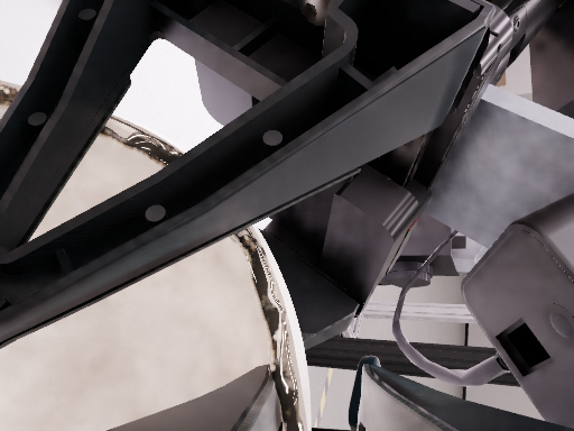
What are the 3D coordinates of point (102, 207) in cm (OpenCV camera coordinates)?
(-2.5, -0.1, 6.5)

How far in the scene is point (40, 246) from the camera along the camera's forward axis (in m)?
0.064

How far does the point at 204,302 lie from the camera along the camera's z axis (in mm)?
139

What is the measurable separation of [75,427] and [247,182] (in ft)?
0.376

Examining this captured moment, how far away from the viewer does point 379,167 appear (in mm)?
131

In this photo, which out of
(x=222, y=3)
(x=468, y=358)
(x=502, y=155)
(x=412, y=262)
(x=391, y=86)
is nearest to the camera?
(x=391, y=86)

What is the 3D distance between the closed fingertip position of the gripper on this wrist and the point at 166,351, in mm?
63

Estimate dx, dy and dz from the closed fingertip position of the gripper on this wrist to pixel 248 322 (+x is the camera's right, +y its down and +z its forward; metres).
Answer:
(-0.016, -0.009, 0.029)

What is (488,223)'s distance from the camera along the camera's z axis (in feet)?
0.464

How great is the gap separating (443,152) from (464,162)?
0.54 inches

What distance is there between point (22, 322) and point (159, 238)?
0.067ft

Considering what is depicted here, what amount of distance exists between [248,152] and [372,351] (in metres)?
1.660

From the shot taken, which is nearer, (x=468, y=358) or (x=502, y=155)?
(x=502, y=155)

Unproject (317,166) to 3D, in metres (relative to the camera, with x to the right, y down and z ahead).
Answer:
(0.004, -0.007, 0.070)

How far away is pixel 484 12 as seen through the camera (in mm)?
63

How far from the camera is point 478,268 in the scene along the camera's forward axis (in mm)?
115

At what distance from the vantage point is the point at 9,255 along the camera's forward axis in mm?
64

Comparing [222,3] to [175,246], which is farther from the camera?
[222,3]

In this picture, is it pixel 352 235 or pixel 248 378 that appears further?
pixel 352 235

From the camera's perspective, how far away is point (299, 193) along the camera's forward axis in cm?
7.4

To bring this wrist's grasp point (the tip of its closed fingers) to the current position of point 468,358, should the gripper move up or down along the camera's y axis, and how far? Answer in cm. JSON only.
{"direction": "down", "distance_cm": 40.7}

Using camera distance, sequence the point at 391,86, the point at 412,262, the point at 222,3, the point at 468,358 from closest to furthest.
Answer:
1. the point at 391,86
2. the point at 222,3
3. the point at 412,262
4. the point at 468,358

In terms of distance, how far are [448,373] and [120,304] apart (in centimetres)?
12.4

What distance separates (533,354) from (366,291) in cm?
5.3

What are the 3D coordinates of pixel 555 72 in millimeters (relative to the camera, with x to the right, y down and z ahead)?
(99, -53, 179)

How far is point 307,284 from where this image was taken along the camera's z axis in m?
0.170

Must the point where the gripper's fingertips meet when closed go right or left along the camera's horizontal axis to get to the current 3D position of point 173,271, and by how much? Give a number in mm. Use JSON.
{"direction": "left", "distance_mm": 39}
